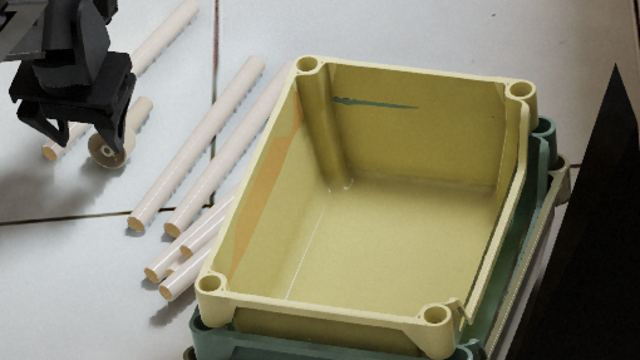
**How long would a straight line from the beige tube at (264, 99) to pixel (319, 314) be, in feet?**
1.6

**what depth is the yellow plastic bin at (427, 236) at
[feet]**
10.1

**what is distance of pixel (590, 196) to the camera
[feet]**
9.5

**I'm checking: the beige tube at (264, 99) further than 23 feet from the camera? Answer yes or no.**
no

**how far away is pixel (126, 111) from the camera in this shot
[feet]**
10.6

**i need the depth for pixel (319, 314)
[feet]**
9.4

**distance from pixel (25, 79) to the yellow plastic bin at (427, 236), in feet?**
1.4

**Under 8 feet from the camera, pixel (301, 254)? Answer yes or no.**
no

